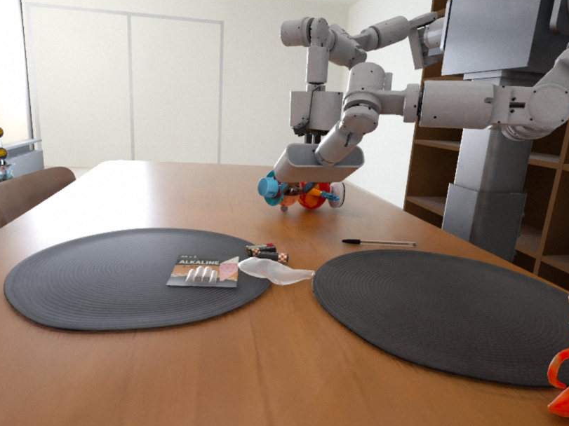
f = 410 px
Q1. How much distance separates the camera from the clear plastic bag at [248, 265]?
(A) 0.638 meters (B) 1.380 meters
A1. (A) 0.638 meters

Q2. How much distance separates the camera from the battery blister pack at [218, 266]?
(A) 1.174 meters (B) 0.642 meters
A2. (B) 0.642 meters

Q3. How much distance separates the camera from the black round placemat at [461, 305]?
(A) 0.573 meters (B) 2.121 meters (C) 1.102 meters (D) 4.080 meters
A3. (A) 0.573 meters

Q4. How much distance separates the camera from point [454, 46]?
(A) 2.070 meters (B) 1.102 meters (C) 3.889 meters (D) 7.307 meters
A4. (B) 1.102 meters

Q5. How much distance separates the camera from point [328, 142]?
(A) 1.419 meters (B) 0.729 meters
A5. (B) 0.729 meters

